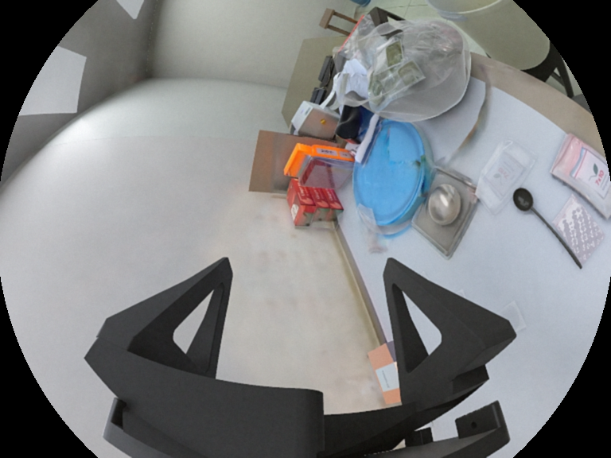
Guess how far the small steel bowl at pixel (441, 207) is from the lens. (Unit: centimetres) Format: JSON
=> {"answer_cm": 42}
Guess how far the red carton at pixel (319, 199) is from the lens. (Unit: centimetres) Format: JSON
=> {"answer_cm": 84}
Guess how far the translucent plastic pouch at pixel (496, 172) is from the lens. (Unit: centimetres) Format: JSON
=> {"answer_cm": 28}
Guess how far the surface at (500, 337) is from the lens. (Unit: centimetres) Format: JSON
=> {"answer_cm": 4}
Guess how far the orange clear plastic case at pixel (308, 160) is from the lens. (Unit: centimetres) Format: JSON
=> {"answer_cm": 72}
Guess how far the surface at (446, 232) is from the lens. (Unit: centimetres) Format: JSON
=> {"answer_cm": 41}
